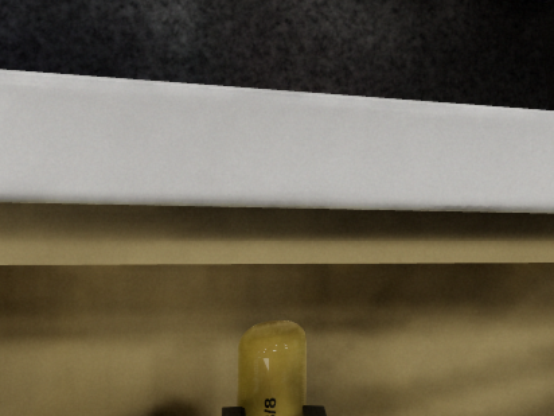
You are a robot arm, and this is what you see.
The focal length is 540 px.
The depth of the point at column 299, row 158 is 8.6 cm.
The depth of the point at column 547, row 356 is 25.6 cm.
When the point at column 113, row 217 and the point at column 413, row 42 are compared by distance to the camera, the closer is the point at column 113, row 217.
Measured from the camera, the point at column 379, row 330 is 22.9 cm away.
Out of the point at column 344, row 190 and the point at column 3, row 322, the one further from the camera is the point at column 3, row 322.
